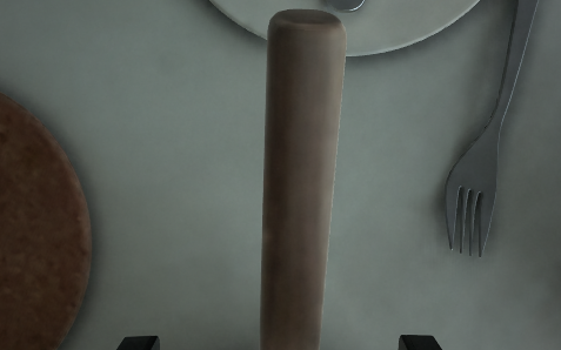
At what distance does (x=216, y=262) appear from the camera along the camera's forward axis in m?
0.268

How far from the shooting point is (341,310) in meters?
0.269

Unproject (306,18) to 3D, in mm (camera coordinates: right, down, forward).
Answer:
(4, -24, 78)

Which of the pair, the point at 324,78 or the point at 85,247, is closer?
the point at 324,78

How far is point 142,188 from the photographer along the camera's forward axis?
0.883ft

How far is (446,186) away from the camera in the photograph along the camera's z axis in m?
0.271

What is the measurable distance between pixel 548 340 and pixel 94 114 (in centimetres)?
27.4

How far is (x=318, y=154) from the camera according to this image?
3.30 inches

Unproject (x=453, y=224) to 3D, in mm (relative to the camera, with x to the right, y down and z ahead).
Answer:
(89, 26, 262)

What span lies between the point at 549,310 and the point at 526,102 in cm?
11.4

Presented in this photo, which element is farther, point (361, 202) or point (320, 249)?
point (361, 202)

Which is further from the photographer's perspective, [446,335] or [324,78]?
[446,335]

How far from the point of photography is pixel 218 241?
26.9 centimetres

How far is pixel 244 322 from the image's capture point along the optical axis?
267 mm

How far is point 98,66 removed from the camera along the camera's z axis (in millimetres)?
272

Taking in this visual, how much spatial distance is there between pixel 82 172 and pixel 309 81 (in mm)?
222

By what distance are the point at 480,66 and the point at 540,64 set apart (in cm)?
3.3
